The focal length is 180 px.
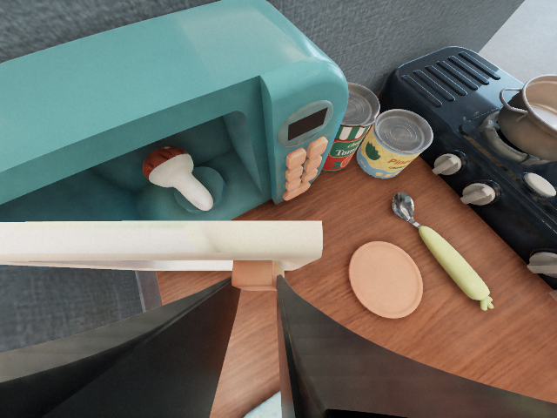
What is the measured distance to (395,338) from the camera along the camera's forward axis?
180 mm

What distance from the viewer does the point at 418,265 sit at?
0.674 ft

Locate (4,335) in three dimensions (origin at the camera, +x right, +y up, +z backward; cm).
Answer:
(-21.5, -9.9, -13.8)

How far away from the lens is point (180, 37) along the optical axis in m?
0.103

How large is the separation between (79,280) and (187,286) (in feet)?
0.396

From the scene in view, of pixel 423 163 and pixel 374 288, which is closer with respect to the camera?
pixel 374 288

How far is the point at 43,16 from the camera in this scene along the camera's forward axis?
105 mm

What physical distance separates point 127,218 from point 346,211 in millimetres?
253

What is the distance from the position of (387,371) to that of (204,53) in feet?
0.460

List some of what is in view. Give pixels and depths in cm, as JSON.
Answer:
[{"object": "orange plate", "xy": [372, 279], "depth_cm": 19.5}, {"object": "small spoon", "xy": [439, 251], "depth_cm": 19.7}]

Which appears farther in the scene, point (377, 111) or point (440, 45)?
point (440, 45)

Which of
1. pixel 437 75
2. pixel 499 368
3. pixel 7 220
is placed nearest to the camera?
pixel 7 220

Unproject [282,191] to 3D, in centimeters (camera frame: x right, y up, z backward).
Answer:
(0.4, 2.0, -20.2)

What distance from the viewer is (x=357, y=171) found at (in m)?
0.252

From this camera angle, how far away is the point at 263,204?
235mm

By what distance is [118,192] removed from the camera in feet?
0.641

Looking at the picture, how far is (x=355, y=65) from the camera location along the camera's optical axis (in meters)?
0.246

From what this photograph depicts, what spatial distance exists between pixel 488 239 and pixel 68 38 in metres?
0.435
